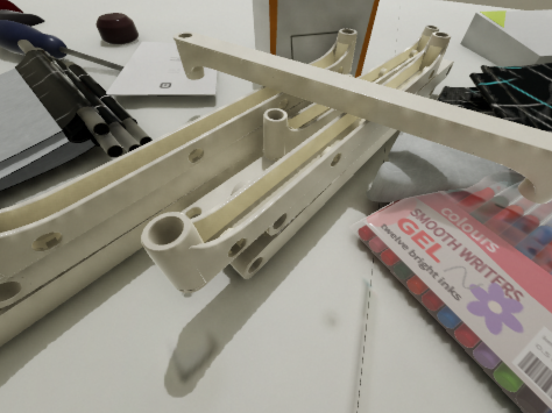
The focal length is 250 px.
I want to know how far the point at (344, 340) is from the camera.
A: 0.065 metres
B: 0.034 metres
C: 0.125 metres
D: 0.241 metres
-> C
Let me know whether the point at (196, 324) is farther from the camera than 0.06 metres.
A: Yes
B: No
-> A
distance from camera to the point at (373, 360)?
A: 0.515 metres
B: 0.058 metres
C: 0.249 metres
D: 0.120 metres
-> D
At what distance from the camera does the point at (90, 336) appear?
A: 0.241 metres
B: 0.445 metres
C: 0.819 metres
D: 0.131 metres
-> D
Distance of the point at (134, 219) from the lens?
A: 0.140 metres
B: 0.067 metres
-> A
